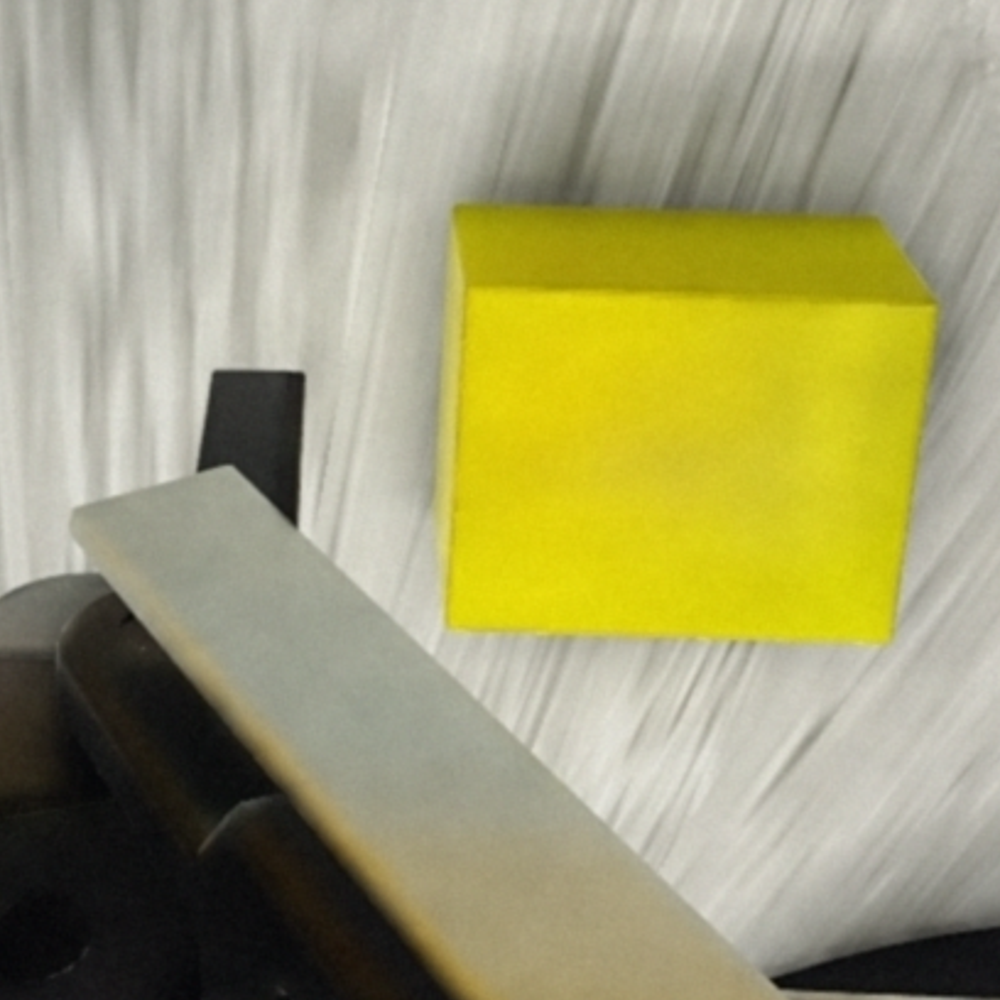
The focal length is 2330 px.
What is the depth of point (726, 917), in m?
0.218
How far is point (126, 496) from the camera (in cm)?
11.9
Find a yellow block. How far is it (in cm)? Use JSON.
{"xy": [667, 400], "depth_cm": 17.6}
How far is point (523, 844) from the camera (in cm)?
8.9
